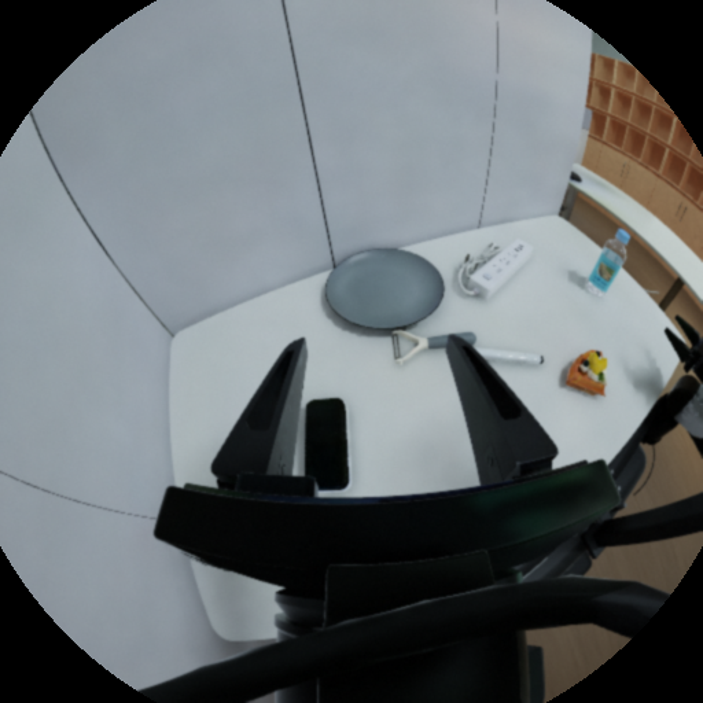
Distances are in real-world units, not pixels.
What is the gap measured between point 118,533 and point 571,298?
86.8 cm

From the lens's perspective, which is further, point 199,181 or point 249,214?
point 249,214

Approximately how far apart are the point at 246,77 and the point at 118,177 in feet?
0.800

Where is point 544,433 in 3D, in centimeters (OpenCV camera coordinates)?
(5.8, 2.4, 6.7)

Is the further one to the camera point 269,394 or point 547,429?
point 547,429

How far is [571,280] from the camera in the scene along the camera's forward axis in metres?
0.498

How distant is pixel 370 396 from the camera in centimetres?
40.5

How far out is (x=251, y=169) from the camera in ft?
1.176

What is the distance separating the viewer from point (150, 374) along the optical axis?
1.332 feet

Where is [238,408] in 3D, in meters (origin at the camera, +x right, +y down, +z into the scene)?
(-0.183, 0.092, 0.416)

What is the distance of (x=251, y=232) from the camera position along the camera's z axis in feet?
1.473

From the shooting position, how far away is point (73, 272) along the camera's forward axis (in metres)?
0.242

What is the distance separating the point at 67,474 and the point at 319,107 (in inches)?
23.05

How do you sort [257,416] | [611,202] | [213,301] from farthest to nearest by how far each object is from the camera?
1. [611,202]
2. [213,301]
3. [257,416]

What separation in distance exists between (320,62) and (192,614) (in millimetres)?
804

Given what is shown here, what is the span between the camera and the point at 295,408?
0.328ft

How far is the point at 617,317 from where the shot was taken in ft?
1.391
